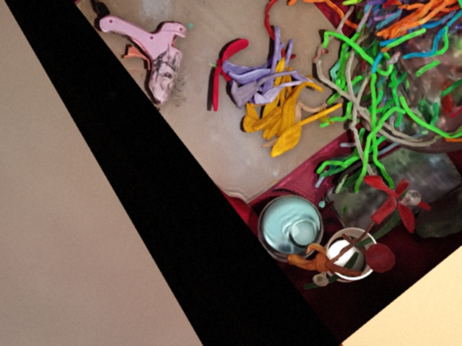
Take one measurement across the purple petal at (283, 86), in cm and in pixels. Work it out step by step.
Real size ≈ 7.0 cm
Endpoints: (254, 101), (304, 77)
Size in pixels = √((304 − 254)² + (101 − 77)²) = 55 px
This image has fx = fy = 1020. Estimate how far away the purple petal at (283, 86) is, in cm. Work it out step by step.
Depth = focal length × real size ÷ size in pixels = 1020 × 7.0 ÷ 55 = 129.8 cm
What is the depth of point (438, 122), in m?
1.254
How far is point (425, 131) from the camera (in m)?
1.248
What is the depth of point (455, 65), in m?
1.225
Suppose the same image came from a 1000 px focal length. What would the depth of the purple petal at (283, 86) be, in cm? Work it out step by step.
Depth = focal length × real size ÷ size in pixels = 1000 × 7.0 ÷ 55 = 127.3 cm
